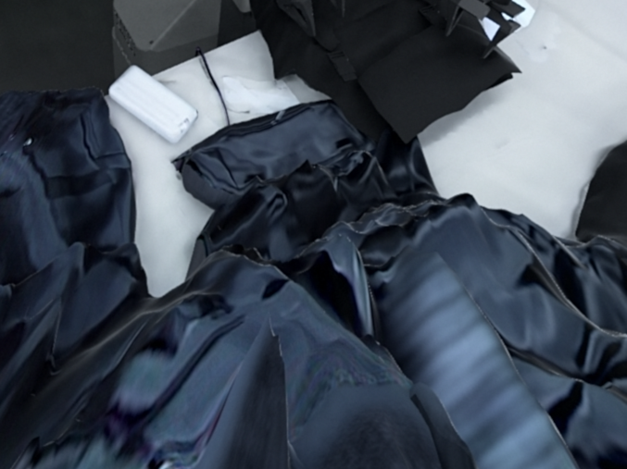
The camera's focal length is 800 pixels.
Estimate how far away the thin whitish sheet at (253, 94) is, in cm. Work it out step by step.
Real size ≈ 12.1 cm
Endpoints: (225, 94), (293, 94)
Size in the image = 293 - 225 = 68 px
Depth = focal length · real size / size in the image = 800 · 12.1 / 68 = 142.4 cm
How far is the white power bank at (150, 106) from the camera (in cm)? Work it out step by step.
Real size ≈ 7.2 cm
Endpoints: (141, 120), (165, 87)
Size in the image = √((165 - 141)² + (120 - 87)²) = 41 px
Depth = focal length · real size / size in the image = 800 · 7.2 / 41 = 140.5 cm
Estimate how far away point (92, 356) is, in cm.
95.0
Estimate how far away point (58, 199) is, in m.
1.18
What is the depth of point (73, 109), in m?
1.30
